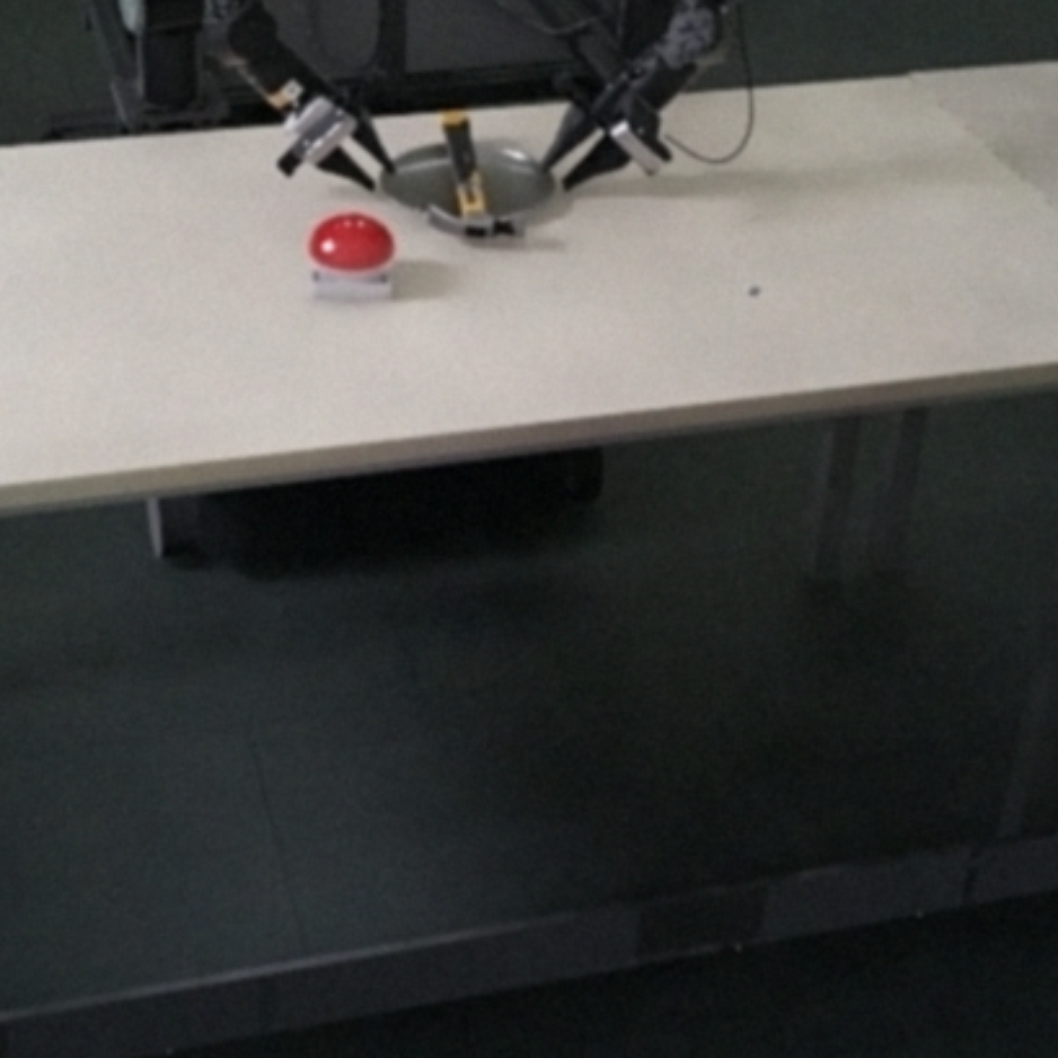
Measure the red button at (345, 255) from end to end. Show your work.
Actual size: about 8.7 cm
Edge pixels: (307, 254), (393, 258)
Apparent size = sqrt((393 - 307)^2 + (258 - 254)^2) = 86 px
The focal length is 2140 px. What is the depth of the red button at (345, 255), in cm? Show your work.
Depth = focal length * actual size / apparent size = 2140 * 8.7 / 86 = 216.5 cm
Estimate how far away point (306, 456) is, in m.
1.961
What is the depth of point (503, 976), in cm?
237.1
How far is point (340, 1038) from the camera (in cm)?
231.5
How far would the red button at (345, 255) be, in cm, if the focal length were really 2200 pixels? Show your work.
Depth = focal length * actual size / apparent size = 2200 * 8.7 / 86 = 222.6 cm
